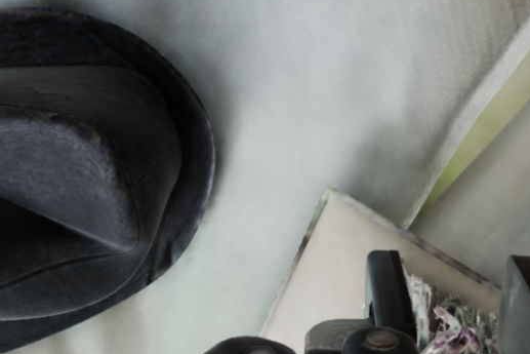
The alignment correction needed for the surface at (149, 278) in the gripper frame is 14 cm left and 14 cm down.
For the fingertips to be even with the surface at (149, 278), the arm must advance 30 cm.
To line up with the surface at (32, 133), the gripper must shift left.
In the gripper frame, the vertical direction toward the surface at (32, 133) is down.
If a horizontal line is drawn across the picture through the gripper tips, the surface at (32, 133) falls above it.
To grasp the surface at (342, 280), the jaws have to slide left.
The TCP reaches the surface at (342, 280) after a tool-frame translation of 1 cm left, 12 cm down and 27 cm forward.
